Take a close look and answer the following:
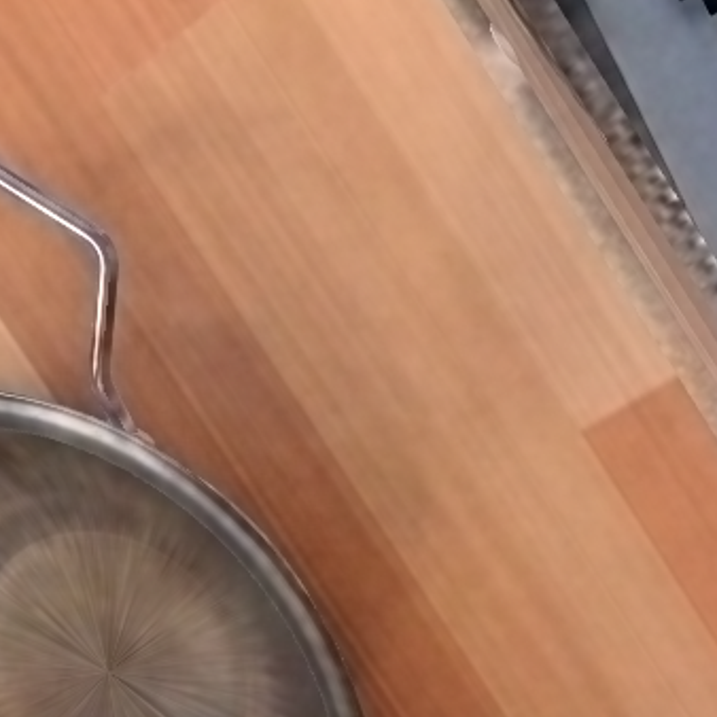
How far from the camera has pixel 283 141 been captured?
173mm

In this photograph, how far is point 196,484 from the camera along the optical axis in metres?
0.153

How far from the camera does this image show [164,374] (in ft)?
0.604

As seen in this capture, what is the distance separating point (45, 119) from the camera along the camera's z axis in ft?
0.595

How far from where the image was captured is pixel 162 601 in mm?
190

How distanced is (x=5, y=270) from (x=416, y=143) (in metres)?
0.060

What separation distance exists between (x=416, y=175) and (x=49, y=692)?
0.306 feet

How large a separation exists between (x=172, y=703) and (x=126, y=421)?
5.4 centimetres

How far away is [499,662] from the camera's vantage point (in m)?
0.179

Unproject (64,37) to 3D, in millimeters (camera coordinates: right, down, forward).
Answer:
(-37, -40, 178)

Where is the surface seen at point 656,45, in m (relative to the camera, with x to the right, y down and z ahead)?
(0.052, -0.054, 0.246)

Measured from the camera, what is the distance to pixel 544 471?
0.564 ft

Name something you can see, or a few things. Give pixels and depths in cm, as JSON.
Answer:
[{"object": "silver metal pan", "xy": [153, 671], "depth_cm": 19.3}]

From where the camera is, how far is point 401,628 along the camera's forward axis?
0.597 feet
